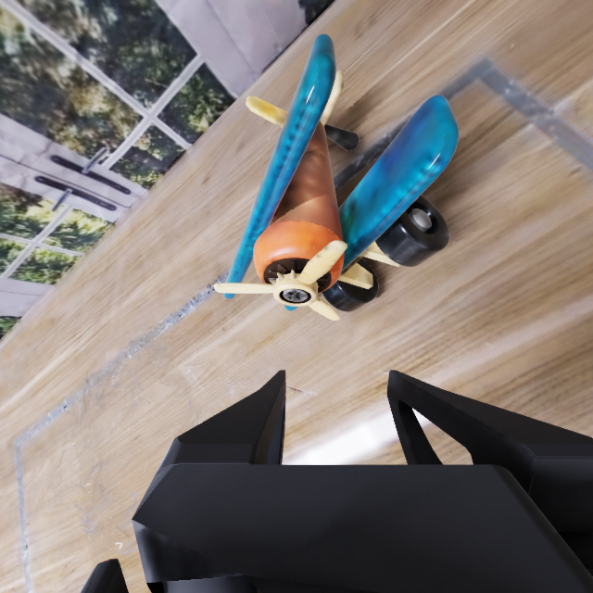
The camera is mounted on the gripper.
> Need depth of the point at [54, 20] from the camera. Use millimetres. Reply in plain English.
It's 318 millimetres away.
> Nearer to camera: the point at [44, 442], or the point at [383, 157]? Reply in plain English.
Looks like the point at [383, 157].
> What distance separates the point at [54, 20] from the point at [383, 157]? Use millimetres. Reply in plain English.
I get 407 millimetres.
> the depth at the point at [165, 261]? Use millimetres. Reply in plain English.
Approximately 497 millimetres.
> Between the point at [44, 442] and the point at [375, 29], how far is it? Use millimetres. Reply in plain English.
~917 millimetres
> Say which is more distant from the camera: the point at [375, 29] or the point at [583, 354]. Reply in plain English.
the point at [375, 29]
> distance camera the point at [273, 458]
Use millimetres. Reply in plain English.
Somewhere near 107 millimetres.
